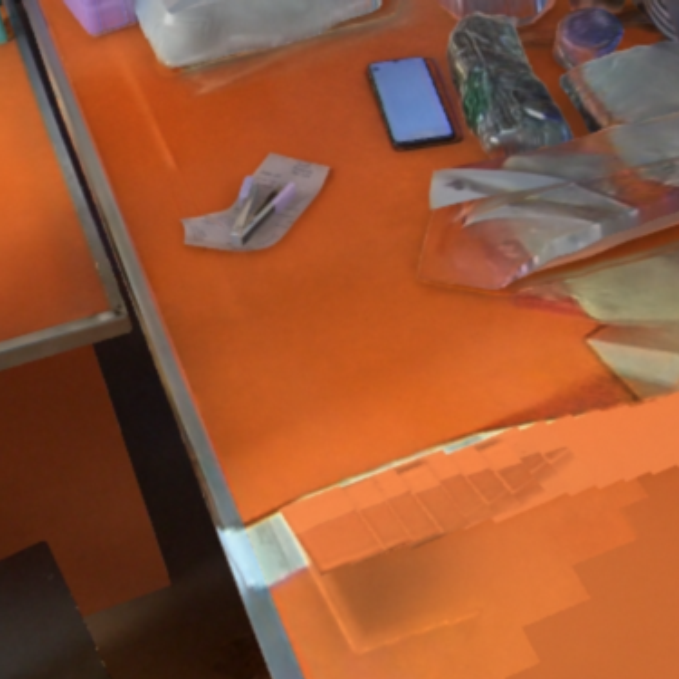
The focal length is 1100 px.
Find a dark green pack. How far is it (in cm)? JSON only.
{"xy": [489, 42], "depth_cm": 135.6}
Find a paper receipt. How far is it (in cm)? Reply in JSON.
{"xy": [274, 172], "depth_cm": 128.9}
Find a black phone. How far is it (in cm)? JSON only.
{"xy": [397, 100], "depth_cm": 137.5}
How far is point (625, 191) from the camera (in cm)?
121.0
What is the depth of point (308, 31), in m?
1.468
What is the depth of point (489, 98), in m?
1.299
